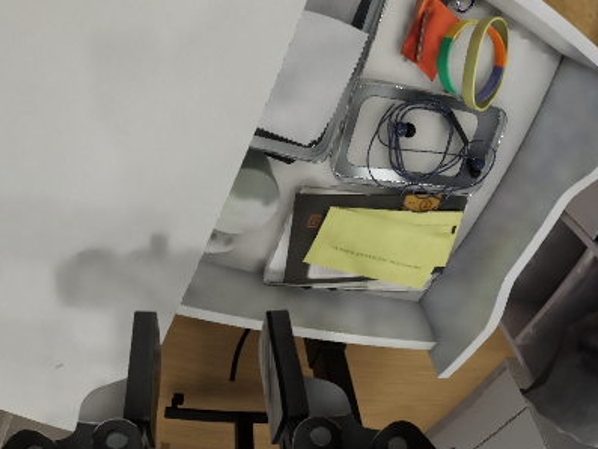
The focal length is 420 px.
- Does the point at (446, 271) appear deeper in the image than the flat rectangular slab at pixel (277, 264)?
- Yes
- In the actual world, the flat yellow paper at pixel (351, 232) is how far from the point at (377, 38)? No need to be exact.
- 6 inches
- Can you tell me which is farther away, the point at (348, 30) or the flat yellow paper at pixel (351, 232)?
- The flat yellow paper at pixel (351, 232)
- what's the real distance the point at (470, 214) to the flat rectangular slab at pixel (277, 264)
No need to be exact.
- 8 inches
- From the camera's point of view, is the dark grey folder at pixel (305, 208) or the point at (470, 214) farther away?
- The point at (470, 214)
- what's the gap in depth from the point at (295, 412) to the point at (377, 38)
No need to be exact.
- 7 inches
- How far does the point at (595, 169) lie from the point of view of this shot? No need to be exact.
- 11 inches
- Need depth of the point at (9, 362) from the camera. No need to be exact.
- 8 inches
